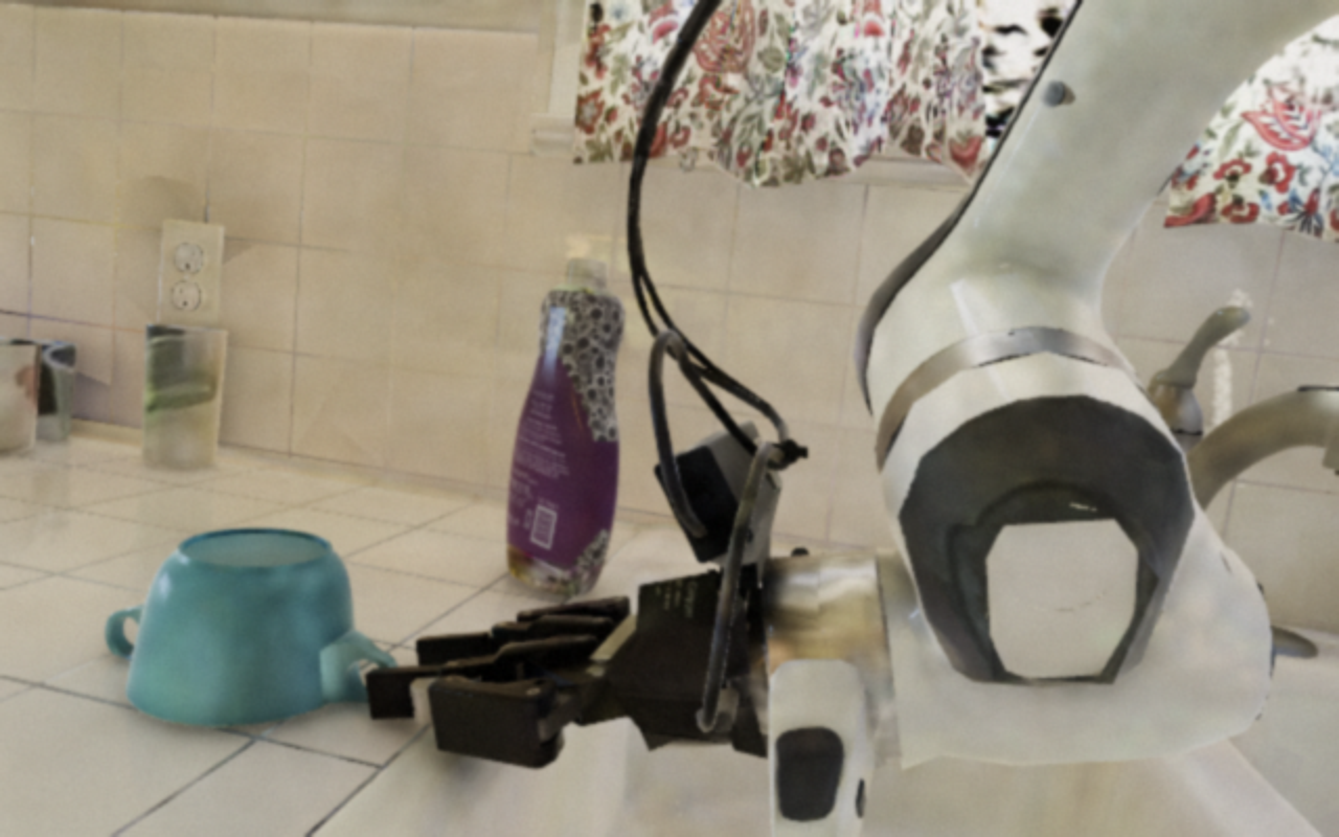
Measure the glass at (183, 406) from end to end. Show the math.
Real size ≈ 13.6 cm
Endpoints: (181, 466), (186, 326)
Size in the image = sqrt((186 - 181)^2 + (466 - 326)^2) = 140 px
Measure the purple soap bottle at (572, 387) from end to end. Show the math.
Real size ≈ 22.9 cm
Endpoints: (552, 593), (586, 259)
Size in the image = sqrt((586 - 552)^2 + (593 - 259)^2) = 336 px
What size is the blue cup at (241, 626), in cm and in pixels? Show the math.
Real size ≈ 12.1 cm
Endpoints: (113, 654), (353, 602)
Size in the image = sqrt((353 - 113)^2 + (654 - 602)^2) = 246 px
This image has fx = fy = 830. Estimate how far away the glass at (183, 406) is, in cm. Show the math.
Distance from the camera = focal length * real size / size in the image = 830 * 13.6 / 140 = 80.6 cm
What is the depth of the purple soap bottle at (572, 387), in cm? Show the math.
Distance from the camera = focal length * real size / size in the image = 830 * 22.9 / 336 = 56.6 cm
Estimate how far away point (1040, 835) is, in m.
0.62
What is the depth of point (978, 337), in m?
0.28
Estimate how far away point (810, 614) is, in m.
0.32
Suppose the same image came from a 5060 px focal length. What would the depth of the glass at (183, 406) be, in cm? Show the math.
Distance from the camera = focal length * real size / size in the image = 5060 * 13.6 / 140 = 491.5 cm
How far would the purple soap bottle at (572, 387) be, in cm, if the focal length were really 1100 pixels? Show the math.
Distance from the camera = focal length * real size / size in the image = 1100 * 22.9 / 336 = 75.0 cm
